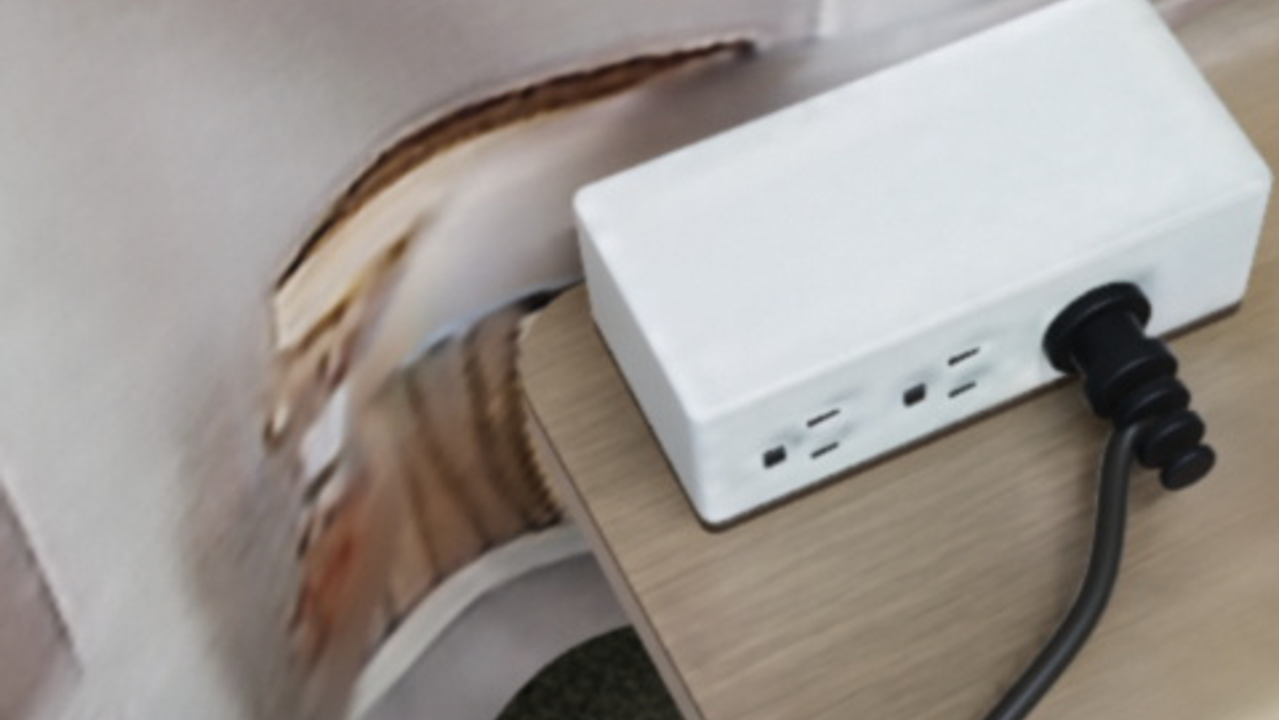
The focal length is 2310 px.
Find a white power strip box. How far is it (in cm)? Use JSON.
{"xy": [861, 294], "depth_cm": 47.4}
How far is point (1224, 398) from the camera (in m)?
0.518
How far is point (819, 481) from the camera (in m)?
0.504
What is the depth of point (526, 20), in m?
0.455
